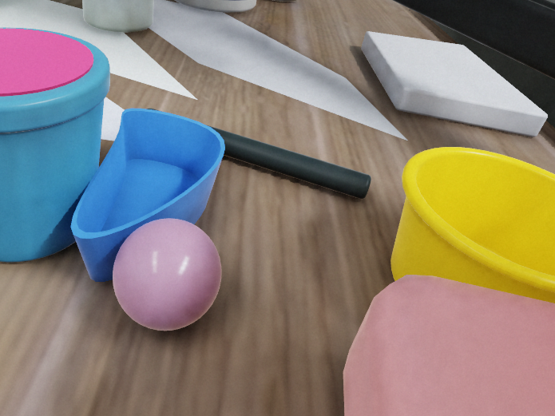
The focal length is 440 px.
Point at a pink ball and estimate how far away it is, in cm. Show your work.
Position in the image: (152, 278)
Edges: (166, 218), (166, 330)
Size in the image = 330 − 218 = 112 px
Physical size ≈ 3.6 cm
Depth = focal length × physical size / size in the image = 440 × 3.6 / 112 = 14.1 cm
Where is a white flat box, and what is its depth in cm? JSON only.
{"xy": [464, 91], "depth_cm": 33.9}
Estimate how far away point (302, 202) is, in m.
0.229
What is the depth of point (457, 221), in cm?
21.1
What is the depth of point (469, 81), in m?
0.359
